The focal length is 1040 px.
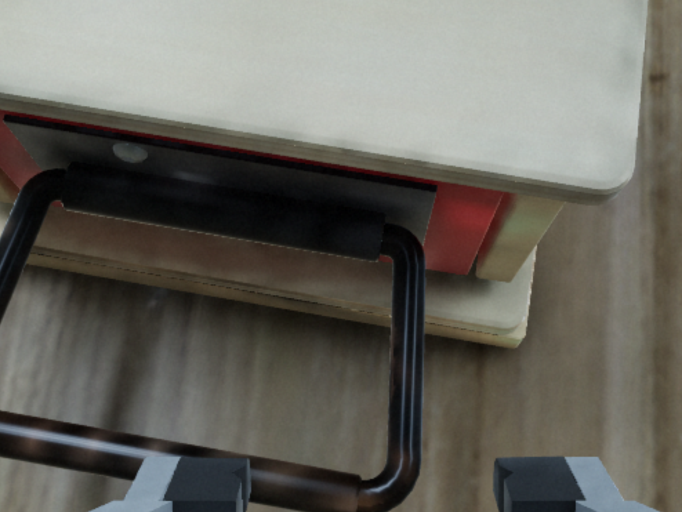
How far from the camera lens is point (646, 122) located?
0.999ft

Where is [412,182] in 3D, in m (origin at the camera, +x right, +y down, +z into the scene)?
(0.014, -0.015, 0.206)

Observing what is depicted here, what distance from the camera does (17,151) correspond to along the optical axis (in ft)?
0.762

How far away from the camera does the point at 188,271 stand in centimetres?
27.1

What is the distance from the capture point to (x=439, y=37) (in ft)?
0.573

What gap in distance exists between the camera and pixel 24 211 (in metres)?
0.225

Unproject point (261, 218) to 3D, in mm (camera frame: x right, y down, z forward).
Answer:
(-17, -8, 222)

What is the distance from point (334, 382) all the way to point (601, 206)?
0.091m

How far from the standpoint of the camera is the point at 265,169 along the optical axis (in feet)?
0.688

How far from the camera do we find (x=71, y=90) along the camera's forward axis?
172 mm

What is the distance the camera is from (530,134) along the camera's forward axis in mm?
170

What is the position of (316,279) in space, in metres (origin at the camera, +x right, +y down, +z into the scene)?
(-0.006, 0.006, 0.270)

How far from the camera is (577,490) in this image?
139 millimetres
